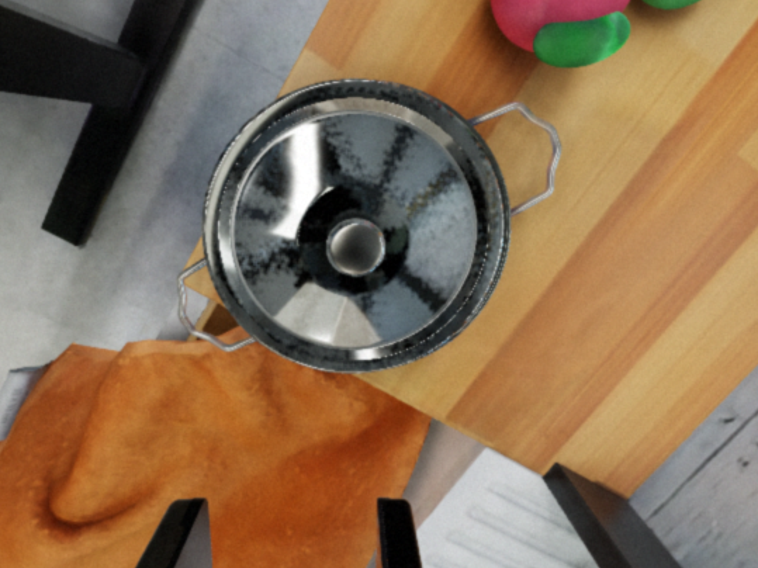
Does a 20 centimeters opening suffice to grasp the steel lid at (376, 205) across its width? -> yes
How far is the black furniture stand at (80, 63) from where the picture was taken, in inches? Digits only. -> 19.5
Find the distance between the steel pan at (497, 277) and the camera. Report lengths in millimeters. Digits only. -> 137
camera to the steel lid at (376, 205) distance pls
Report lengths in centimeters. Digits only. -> 12.7
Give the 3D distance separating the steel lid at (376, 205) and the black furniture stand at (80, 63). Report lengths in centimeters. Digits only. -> 54.8
